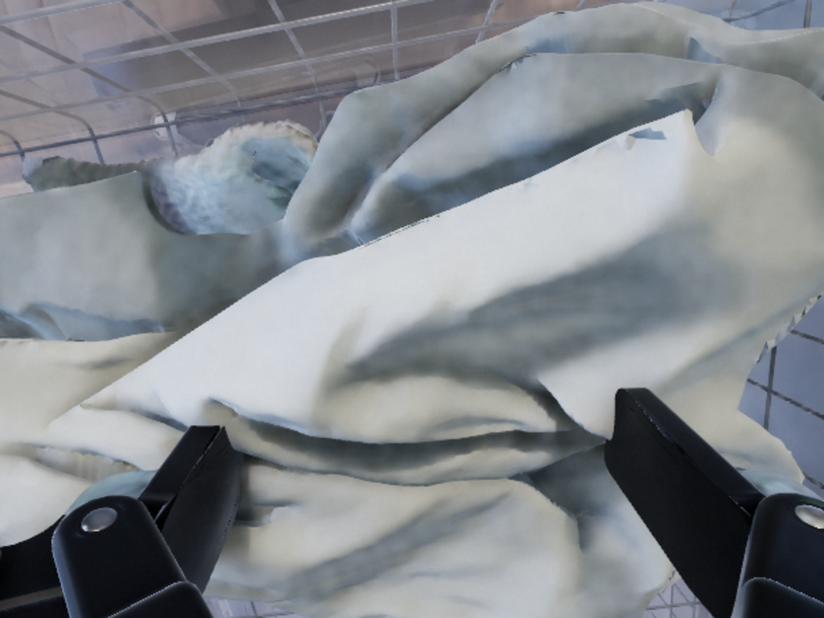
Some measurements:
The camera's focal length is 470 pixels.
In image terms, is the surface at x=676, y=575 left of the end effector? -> nope
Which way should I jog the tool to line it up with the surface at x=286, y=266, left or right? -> left
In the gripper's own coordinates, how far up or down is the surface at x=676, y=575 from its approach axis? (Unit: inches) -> 3.6 in down
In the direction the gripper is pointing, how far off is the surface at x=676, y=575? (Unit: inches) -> about 0.9 in
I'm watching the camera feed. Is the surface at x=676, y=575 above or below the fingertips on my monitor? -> below
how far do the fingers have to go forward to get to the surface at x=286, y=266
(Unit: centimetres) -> about 2.6 cm
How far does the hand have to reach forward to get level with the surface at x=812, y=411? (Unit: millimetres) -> about 64 mm
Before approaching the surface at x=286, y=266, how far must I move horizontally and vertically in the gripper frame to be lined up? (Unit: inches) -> 1.6 in to the left / 1.1 in up
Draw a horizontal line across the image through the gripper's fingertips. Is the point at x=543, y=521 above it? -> nope
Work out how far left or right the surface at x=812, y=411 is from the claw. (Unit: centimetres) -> 17.0 cm to the right
